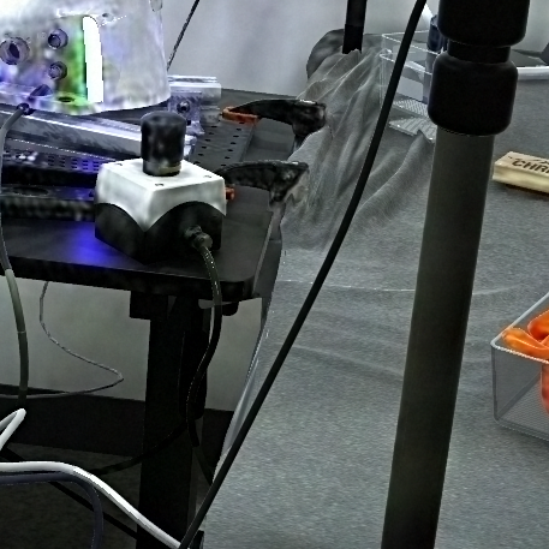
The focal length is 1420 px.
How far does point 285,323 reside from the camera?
103.6 centimetres

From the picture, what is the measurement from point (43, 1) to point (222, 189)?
0.916 feet

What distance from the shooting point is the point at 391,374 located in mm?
969

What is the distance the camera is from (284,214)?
50.03 inches

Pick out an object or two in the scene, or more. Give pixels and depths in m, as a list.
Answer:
- wooden block (509, 171): 1.378 m
- emergency stop box (157, 185): 1.103 m

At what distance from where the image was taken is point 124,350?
2248 mm

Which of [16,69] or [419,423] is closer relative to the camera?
[419,423]

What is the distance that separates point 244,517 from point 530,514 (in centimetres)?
16.5

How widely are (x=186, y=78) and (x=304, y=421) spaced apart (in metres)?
0.64

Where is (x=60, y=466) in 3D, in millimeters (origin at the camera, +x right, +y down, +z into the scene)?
(-99, 89, 660)

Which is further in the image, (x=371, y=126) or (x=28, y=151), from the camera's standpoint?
(x=371, y=126)

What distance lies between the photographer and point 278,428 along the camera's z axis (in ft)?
2.90

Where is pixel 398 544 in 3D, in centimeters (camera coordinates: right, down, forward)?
(5.3, 11.5, 60.7)

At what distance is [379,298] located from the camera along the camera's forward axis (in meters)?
1.10

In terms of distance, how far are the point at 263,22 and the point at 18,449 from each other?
0.80 meters

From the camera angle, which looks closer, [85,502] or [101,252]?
[101,252]

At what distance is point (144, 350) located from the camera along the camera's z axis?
88.40 inches

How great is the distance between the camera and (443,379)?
0.58 m
